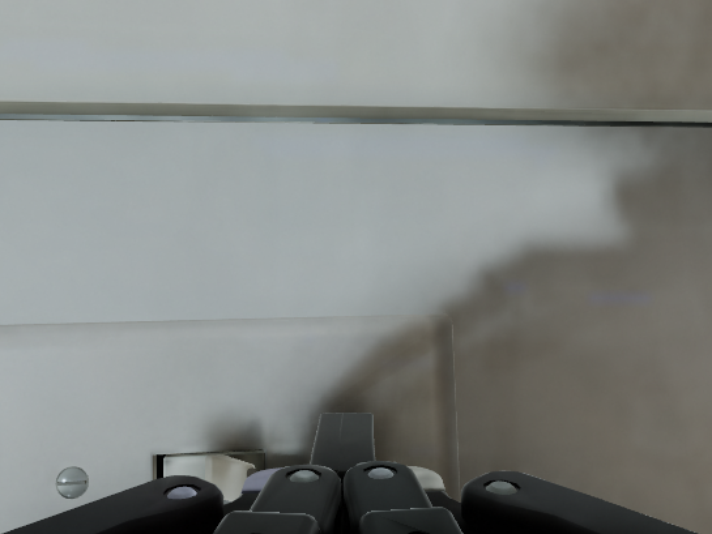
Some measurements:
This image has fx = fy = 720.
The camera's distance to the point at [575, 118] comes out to 0.18 metres.
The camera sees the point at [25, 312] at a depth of 0.16 metres.
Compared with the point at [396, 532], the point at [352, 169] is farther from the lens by 0.09 metres.
